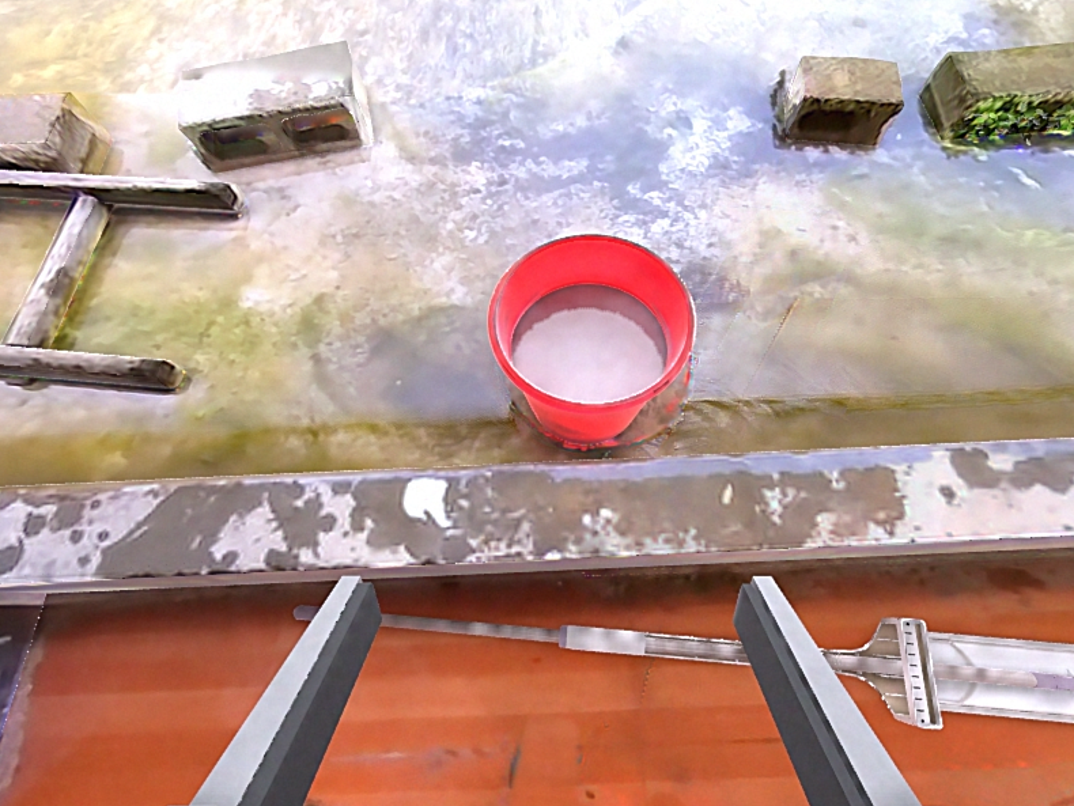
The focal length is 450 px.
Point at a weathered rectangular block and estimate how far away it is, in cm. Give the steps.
Pixel: (836, 90)
Opposite edges: (784, 95), (903, 104)
Size in the image = sqrt((903 - 784)**2 + (104 - 95)**2) = 119 px
Real size ~ 27.2 cm
Depth = focal length * real size / size in the image = 450 * 27.2 / 119 = 102.9 cm
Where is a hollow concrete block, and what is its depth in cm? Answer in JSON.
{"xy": [229, 124], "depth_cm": 102.9}
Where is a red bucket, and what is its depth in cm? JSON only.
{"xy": [571, 345], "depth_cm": 75.0}
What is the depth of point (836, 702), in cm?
7.5
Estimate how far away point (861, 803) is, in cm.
6.3
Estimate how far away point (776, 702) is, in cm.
8.4
